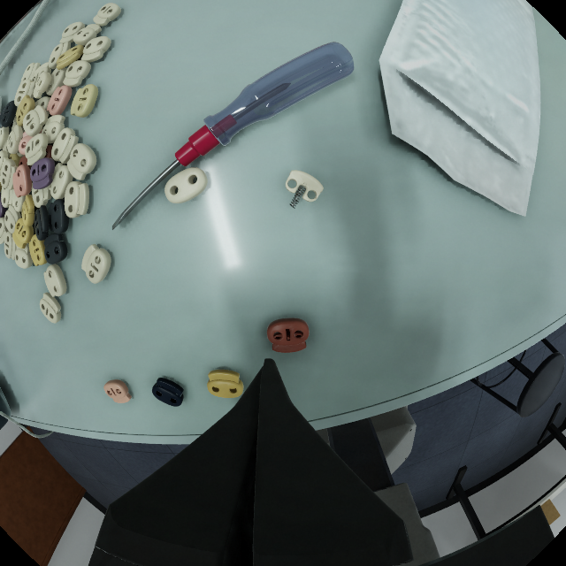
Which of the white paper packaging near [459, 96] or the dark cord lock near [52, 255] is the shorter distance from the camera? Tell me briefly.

The white paper packaging is nearer the lens.

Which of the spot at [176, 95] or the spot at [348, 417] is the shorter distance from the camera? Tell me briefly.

The spot at [176, 95] sits closer.

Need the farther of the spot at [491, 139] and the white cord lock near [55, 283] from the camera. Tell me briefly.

I'd go with the white cord lock near [55, 283].

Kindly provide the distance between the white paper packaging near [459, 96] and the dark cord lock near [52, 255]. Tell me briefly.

Just about 9.0 in.

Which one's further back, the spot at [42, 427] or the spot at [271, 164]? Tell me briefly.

The spot at [42, 427] sits farther back.

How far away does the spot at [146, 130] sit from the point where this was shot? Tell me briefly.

Depth: 3.7 in.

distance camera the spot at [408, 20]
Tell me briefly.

Close to 2.6 in.

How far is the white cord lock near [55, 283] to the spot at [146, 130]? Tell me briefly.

4.0 in

